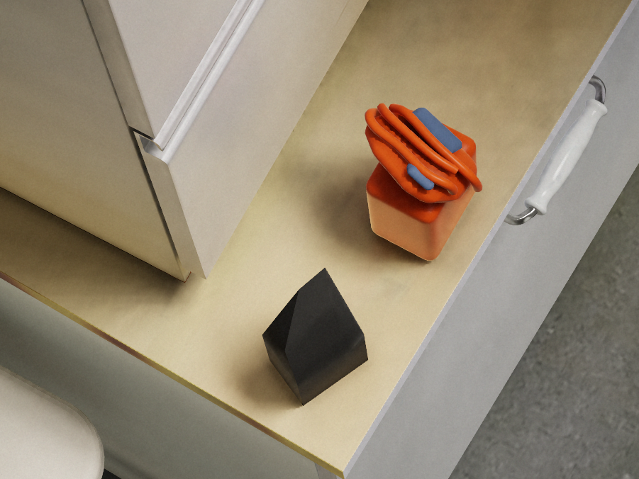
viewer distance to the white-handled drawer at pixel column 543, row 190 ... 2.15 meters.
lens-to-surface at column 630, row 149 distance ... 2.77 meters.
camera depth of the black angular block at pixel column 304, row 344 ... 1.95 meters.
